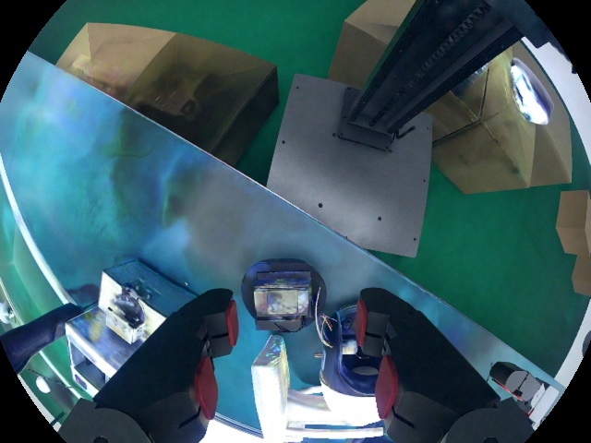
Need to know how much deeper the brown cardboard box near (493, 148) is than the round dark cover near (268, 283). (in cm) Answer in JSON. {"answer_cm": 38.6}
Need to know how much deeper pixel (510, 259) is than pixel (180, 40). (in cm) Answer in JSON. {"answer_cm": 43.8}
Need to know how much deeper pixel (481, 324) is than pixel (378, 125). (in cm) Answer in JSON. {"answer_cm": 54.5}
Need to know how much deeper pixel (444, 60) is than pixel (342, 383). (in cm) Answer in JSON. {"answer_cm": 6.6}
